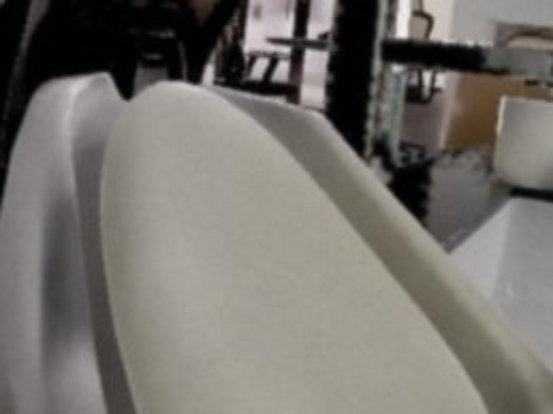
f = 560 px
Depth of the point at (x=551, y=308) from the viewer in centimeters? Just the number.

46.4

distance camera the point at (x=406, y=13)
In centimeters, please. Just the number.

31.9

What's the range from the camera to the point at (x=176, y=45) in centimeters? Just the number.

82.7

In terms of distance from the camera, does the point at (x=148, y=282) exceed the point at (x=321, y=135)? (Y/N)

N.

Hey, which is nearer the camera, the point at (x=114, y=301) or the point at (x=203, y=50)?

point at (x=114, y=301)

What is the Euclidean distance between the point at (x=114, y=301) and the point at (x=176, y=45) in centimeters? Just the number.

80.7

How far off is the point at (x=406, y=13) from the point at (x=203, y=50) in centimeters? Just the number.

71.9

